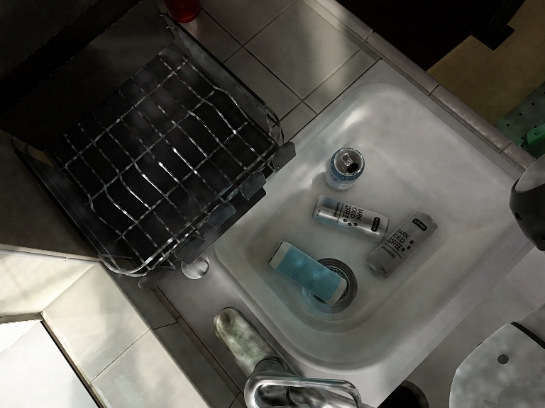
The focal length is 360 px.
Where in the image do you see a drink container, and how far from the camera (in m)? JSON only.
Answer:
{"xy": [347, 157], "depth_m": 0.681}

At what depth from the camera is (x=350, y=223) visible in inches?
28.52

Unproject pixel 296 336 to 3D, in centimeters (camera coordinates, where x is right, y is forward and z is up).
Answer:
(4.2, 61.3, -22.8)

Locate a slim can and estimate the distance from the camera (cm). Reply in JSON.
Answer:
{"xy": [419, 226], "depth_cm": 70.6}

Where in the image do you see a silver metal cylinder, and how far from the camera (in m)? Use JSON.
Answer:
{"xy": [331, 215], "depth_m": 0.729}

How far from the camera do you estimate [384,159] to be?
0.790 meters

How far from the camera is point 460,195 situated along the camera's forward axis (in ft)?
2.242

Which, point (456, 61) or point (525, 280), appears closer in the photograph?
point (525, 280)

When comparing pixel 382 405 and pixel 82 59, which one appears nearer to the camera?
pixel 82 59

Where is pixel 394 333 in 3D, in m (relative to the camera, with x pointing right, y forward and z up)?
(0.191, 0.554, -0.202)

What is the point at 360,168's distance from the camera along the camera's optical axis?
67.9 cm

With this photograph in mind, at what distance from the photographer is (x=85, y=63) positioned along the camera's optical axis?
54.0 centimetres

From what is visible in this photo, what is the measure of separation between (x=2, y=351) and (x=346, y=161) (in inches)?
24.27

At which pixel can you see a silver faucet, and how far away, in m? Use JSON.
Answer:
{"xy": [248, 358], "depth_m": 0.535}

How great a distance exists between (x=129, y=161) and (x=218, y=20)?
32.6 centimetres

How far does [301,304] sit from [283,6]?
0.599 m

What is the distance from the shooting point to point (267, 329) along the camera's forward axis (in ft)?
1.813

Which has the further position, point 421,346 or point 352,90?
point 352,90

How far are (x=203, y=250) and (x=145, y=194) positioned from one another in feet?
0.466

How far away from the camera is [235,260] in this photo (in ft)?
2.255

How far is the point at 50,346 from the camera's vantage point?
489 millimetres

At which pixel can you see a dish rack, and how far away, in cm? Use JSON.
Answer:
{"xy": [86, 215], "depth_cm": 55.4}
